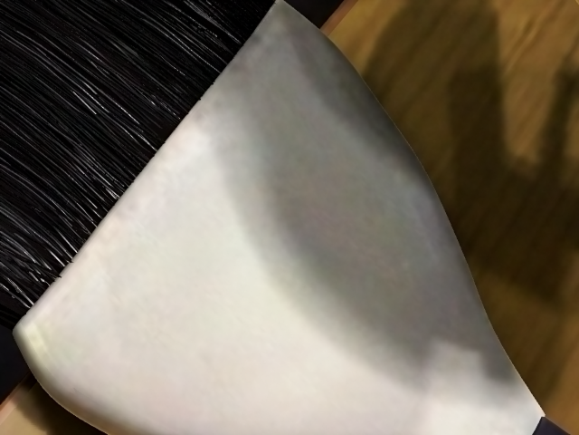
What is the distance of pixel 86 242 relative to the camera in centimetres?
53.9

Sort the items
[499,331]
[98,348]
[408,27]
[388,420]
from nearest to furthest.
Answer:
[98,348] < [388,420] < [499,331] < [408,27]

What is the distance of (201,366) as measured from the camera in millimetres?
546

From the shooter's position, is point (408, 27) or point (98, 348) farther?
point (408, 27)

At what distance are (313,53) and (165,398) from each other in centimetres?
12.1

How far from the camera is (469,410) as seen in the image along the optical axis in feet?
1.896

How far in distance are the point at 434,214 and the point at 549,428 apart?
0.067m

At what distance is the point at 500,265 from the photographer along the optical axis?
0.636 meters

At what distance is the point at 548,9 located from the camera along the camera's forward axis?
69.6cm

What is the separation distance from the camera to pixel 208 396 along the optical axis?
1.783 ft

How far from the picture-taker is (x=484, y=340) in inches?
23.36

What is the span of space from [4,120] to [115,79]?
34 millimetres

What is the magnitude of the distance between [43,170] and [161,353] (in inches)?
2.07

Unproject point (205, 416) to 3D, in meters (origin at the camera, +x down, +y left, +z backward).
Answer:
(0.047, 0.020, -0.540)

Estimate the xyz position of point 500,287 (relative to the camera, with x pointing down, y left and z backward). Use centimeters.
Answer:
(2.0, -5.9, -63.2)

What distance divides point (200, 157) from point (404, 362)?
0.242 ft

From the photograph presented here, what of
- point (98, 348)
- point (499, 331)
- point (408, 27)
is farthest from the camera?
point (408, 27)

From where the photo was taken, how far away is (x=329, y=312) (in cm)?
57.1

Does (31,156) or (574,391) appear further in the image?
(574,391)

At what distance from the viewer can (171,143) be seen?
1.849 ft

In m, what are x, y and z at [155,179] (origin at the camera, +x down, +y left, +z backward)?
(-0.009, 0.033, -0.556)

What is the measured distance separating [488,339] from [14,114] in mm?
139
